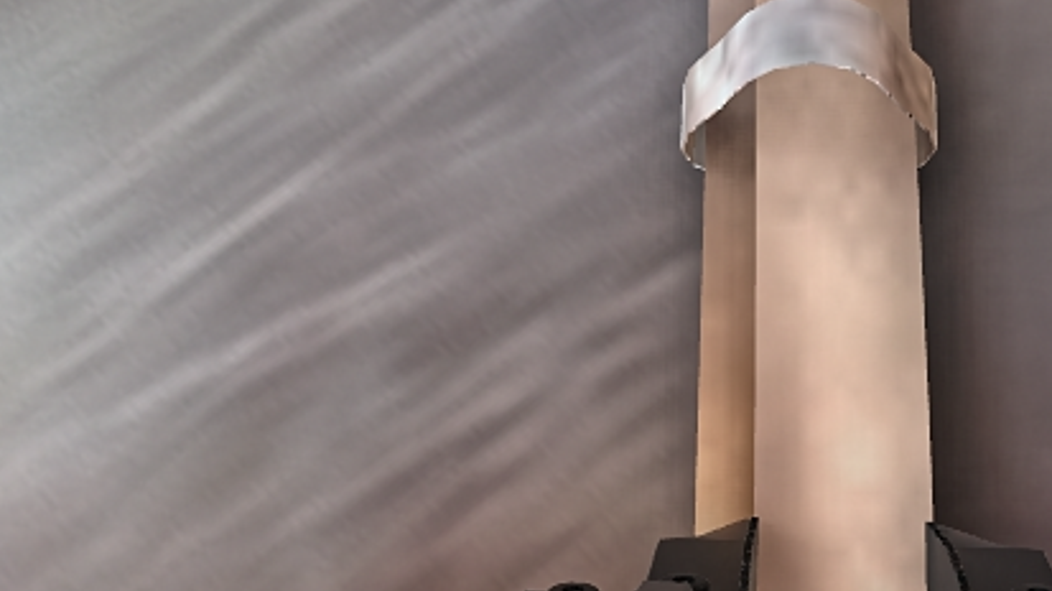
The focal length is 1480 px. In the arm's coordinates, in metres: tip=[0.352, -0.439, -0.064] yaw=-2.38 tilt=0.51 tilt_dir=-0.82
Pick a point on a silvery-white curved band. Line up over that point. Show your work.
Silvery-white curved band: pixel (778, 31)
Going straight down, the gripper lands at: (839, 546)
Error right in the image ~ -0.012 m
Error up in the image ~ 0.076 m
Image right, in the arm's axes = (cos(yaw), sin(yaw)) = (cos(-2.38), sin(-2.38)) = (-0.724, -0.690)
Image up, in the arm's axes = (-sin(yaw), cos(yaw)) = (0.690, -0.724)
Move = error right * image right + error up * image up = -0.012 * (-0.724, -0.690) + 0.076 * (0.690, -0.724) = (0.061, -0.047) m
Target = tip + move = (0.352, -0.439) + (0.061, -0.047) = (0.413, -0.486) m
Distance to move = sqrt(0.061**2 + (-0.047)**2) = 0.077 m
Lined up already (within 0.02 m)? 0.077 >= 0.02, so no
